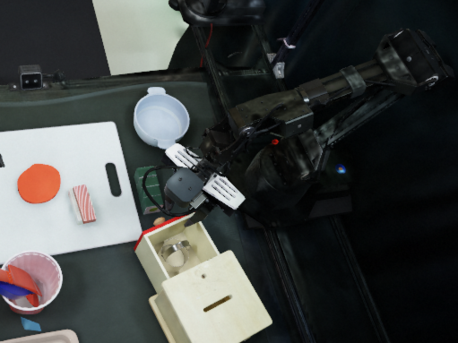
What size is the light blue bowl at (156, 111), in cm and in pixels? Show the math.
Real size ≈ 12.1 cm
Edge pixels: (138, 102), (181, 137)
Size in pixels = √((181 - 138)² + (137 - 102)²) = 55 px
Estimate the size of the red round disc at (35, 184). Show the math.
Real size ≈ 8.2 cm
Edge pixels: (17, 184), (60, 184)
Size in pixels = 60 - 17 = 43 px
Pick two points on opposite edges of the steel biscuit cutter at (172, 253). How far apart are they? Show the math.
Real size ≈ 6.4 cm
Edge pixels: (171, 272), (174, 239)
Size in pixels = √((174 - 171)² + (272 - 239)²) = 33 px
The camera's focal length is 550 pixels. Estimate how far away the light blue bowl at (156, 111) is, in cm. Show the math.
Distance = focal length · real size / size in pixels = 550 · 12.1 / 55 = 121.0 cm
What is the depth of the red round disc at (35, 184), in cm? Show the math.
Distance = focal length · real size / size in pixels = 550 · 8.2 / 43 = 104.9 cm
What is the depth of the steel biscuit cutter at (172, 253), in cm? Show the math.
Distance = focal length · real size / size in pixels = 550 · 6.4 / 33 = 106.7 cm
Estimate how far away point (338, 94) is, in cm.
82.7
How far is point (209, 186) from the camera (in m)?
0.880
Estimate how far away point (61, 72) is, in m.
1.176
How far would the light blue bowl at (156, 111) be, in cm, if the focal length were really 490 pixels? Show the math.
Distance = focal length · real size / size in pixels = 490 · 12.1 / 55 = 107.8 cm
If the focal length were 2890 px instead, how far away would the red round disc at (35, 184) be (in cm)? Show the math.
Distance = focal length · real size / size in pixels = 2890 · 8.2 / 43 = 551.1 cm
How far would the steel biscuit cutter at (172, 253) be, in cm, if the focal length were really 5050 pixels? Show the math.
Distance = focal length · real size / size in pixels = 5050 · 6.4 / 33 = 979.4 cm
